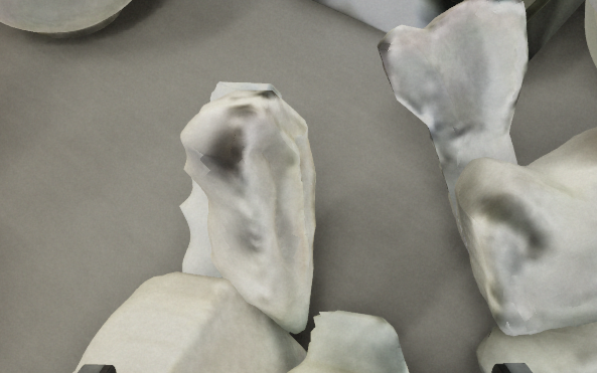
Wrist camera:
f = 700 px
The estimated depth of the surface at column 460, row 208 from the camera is 0.276 m.
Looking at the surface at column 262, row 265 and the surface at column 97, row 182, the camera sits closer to the surface at column 262, row 265.
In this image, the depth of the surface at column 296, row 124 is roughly 0.255 m.
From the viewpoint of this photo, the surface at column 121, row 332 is 0.253 m away.
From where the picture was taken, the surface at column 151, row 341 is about 0.245 m away.
